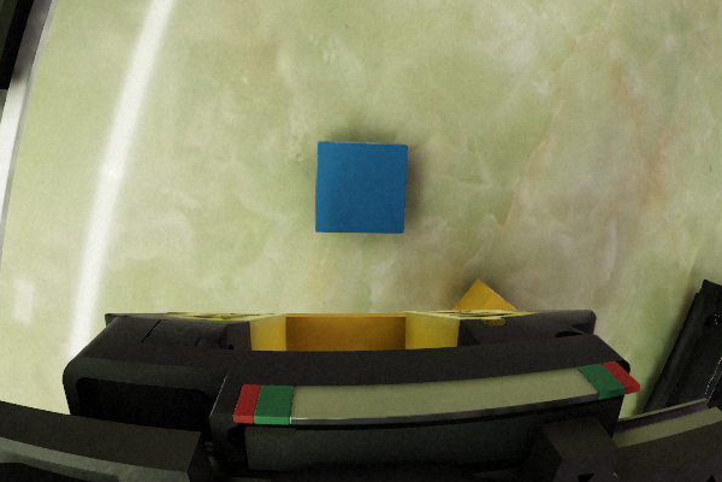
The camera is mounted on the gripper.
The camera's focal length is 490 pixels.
- To pick up the small blue toy brick seen at (370, 200), how wide is it across?
[1] 5.3cm
[2] 1.9cm
[3] 3.2cm
- 3
